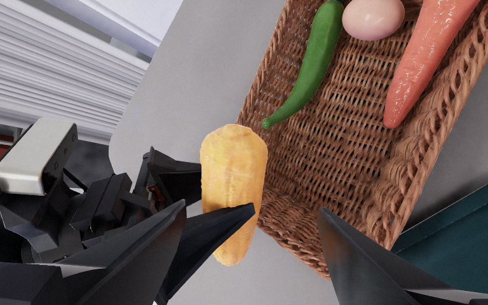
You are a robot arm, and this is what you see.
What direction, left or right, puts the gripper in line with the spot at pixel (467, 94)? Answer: right
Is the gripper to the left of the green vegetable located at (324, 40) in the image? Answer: yes
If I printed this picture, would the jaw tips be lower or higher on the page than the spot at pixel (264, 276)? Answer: higher
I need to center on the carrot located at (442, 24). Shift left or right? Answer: right
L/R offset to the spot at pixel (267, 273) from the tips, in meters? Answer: right by 0.020
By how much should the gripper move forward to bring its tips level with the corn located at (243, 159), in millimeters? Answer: 37
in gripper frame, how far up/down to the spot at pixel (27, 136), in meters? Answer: up by 0.029
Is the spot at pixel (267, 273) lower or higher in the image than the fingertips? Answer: lower
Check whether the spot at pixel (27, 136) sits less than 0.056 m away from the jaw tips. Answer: no
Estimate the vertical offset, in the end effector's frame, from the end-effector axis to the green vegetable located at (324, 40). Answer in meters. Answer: up by 0.089
